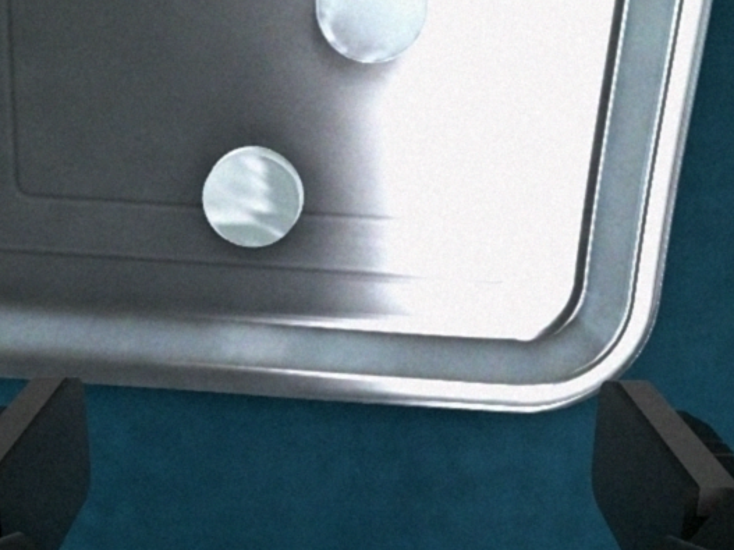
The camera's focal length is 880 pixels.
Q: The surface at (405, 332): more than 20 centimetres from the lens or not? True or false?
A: True.
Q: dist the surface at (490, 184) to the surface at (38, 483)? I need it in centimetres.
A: 18.6
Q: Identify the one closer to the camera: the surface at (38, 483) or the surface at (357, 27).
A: surface at (38, 483)
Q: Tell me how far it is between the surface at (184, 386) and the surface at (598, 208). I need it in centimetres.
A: 14.2
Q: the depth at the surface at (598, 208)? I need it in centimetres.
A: 27.7
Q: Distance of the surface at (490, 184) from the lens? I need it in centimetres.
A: 27.6
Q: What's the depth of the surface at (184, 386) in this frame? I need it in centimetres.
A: 27.5
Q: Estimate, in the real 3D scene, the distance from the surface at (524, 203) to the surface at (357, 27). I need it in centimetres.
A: 7.7
